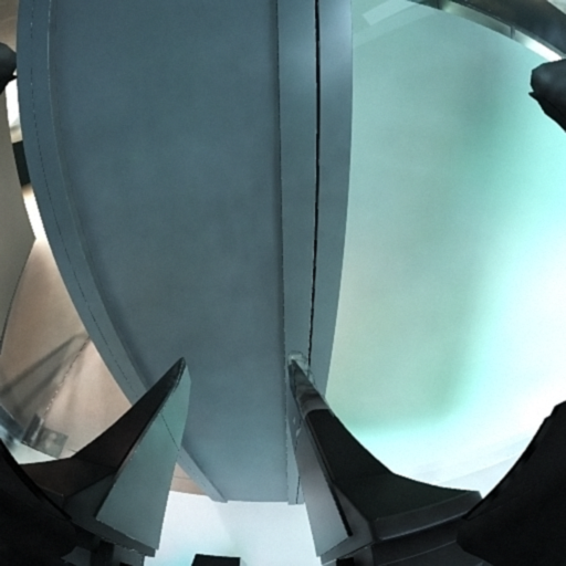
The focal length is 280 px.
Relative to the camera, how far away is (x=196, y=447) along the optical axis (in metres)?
0.49

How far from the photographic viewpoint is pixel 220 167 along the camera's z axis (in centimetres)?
21.5

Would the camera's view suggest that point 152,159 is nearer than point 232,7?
No

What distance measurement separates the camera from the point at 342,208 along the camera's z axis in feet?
0.73

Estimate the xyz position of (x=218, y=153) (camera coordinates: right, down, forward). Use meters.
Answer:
(-0.052, -0.105, 0.208)

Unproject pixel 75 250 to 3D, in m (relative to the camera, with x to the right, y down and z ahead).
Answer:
(-0.217, -0.034, 0.240)

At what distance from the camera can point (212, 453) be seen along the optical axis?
50.8 cm

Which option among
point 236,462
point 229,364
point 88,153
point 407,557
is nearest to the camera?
point 407,557

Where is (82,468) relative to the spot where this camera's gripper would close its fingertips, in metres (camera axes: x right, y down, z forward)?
(-0.032, 0.010, -0.064)

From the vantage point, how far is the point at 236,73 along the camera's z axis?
173mm

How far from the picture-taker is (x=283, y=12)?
0.14 metres

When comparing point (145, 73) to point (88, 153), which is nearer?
point (145, 73)

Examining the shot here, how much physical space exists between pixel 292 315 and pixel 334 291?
0.05 metres

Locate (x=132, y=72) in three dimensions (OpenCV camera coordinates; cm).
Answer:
(-12.4, -17.3, 16.3)

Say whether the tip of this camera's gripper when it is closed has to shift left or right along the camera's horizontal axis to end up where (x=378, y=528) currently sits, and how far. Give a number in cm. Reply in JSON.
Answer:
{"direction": "right", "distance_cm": 3.5}

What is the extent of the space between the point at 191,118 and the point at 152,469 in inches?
8.95

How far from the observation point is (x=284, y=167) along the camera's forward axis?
206mm

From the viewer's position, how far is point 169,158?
0.683ft

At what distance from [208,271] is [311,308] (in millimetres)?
109

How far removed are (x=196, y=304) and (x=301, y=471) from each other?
23.3cm

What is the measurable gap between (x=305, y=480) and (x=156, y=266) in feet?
0.80

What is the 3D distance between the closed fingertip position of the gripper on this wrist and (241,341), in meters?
0.21

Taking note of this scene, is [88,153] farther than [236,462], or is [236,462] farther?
[236,462]

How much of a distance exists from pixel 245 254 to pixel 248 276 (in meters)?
0.02

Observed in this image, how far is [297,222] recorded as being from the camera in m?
0.23

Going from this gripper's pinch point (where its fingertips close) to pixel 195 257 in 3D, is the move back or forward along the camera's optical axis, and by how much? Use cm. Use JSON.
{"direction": "forward", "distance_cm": 14.9}

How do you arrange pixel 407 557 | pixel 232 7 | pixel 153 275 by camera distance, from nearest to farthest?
pixel 407 557 < pixel 232 7 < pixel 153 275
